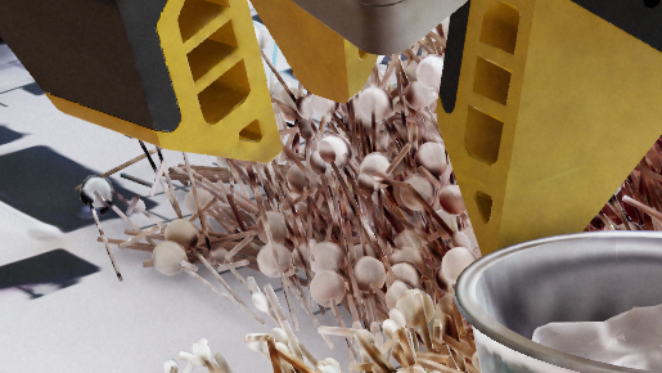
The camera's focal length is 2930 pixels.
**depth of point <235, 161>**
It's about 855 millimeters away.

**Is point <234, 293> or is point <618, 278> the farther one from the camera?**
I think point <234, 293>.

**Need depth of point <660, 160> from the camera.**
Approximately 815 millimeters.

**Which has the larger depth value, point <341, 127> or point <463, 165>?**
Point <341, 127> is deeper.

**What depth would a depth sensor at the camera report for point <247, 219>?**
The camera is 896 millimeters from point <247, 219>.

